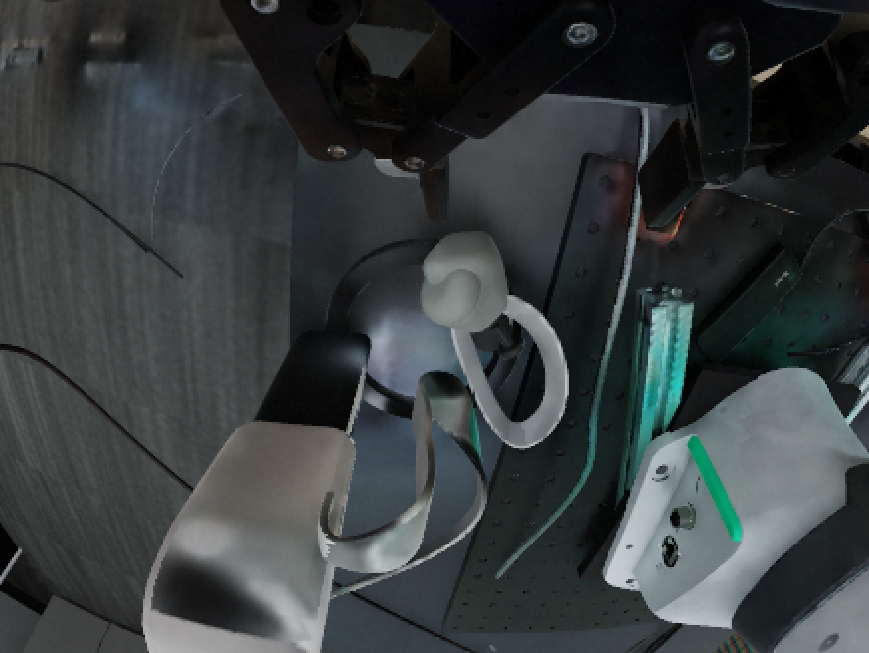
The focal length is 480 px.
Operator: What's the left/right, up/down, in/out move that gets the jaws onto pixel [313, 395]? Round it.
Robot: 10cm to the left, 6cm down and 6cm forward
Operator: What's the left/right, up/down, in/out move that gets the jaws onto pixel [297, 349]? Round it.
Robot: 12cm to the left, 4cm down and 10cm forward
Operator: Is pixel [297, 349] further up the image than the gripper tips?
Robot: no
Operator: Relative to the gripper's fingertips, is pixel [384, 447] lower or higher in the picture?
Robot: lower
